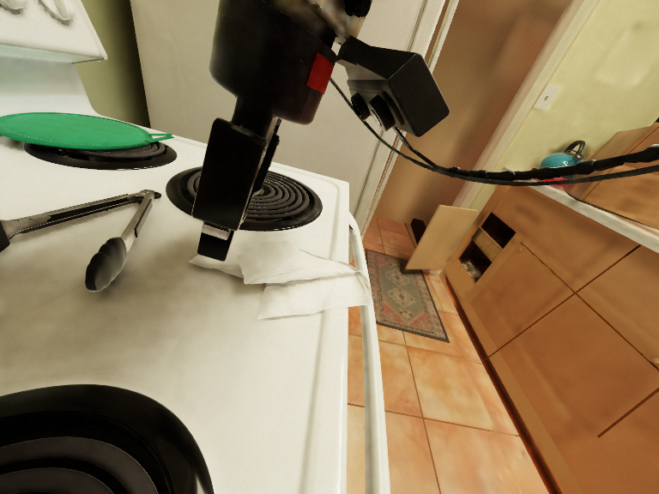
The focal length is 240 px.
Operator: Out of the white tissue paper at (293, 274) and point (305, 460), which is closer in?
Robot: Point (305, 460)
Operator: Does the green round lid at (64, 126) sit beyond the 70 cm mark from the camera? Answer yes or no.
Robot: No
Operator: The oven door at (373, 485) — depth? Use centimeters.
Robot: 18.5 cm
